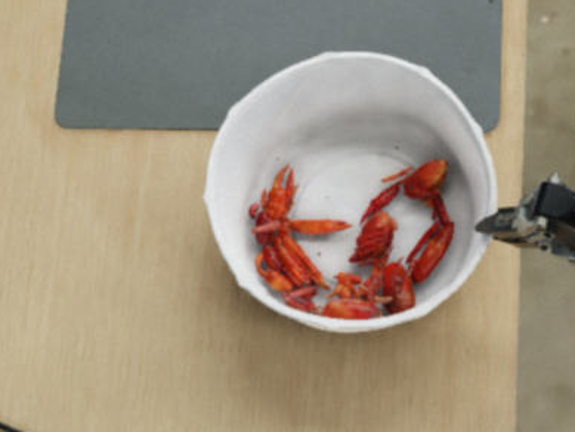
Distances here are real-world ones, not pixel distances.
The distance from pixel 145,187 to pixel 299,141 is 14.6 centimetres.
The z-distance from the camera to pixel 469,332 is 118.0 centimetres.
Measured point to point, the red shell scraps located at 377,233 and pixel 473,160 are 9.8 centimetres apart.
Pixel 299,141 is at a depth of 122.5 centimetres.
The red shell scraps located at 377,233 lie at roughly 116.2 centimetres from the camera.
